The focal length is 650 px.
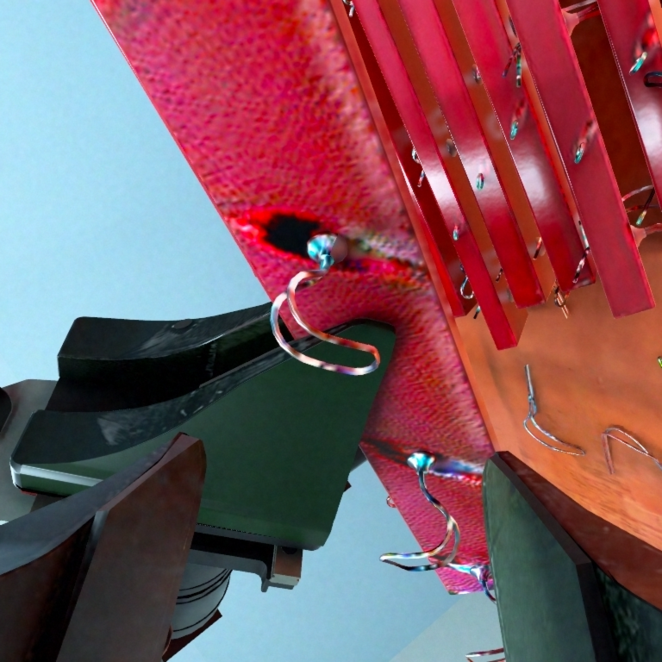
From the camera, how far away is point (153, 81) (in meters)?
0.131

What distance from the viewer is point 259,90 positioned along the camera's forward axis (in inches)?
5.18

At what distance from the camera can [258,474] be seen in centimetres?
19.6

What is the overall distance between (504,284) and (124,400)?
226 millimetres

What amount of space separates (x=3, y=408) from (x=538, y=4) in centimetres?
23.6

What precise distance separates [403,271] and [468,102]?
0.540ft

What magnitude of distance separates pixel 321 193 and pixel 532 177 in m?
0.158

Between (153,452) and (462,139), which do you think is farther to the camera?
(462,139)

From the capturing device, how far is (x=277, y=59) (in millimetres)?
127

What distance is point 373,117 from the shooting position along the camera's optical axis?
0.136 metres

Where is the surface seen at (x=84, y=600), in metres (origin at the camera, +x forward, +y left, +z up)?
(0.088, 0.033, -0.036)

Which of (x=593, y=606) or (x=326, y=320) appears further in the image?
(x=326, y=320)

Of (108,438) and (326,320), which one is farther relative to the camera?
(108,438)

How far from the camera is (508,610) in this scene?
0.402 feet

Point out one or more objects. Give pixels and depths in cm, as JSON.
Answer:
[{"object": "rail", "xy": [551, 49], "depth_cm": 23.3}, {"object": "silver wire hook", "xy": [530, 410], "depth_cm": 44.5}]

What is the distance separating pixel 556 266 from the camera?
28.8cm

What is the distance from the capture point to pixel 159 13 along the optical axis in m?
0.122

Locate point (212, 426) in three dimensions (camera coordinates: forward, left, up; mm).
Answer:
(189, 34, -28)
